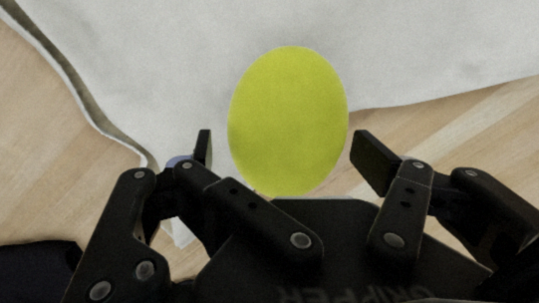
Along the gripper's own up/down axis, how far is pixel <514, 183> from the gripper's pointing line, in mm? Format: JSON Count up as positive.
=> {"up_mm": -74}
Please say if pixel <514, 183> is on the left or right of the tool. Format: JSON
=> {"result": "right"}
depth of pixel <514, 183>
I need it in mm. Format: JSON
=> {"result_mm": 241}
